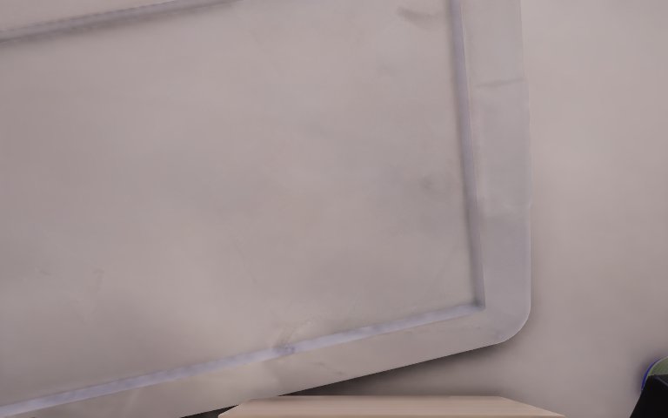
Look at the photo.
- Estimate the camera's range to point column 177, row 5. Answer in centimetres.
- about 13.1 centimetres
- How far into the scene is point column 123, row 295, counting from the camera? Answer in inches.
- about 6.3 inches
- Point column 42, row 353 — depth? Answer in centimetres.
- about 16.5 centimetres
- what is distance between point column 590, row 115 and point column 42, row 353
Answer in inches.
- about 14.3 inches
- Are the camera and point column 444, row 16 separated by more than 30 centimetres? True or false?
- false
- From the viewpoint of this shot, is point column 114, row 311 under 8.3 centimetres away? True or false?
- false
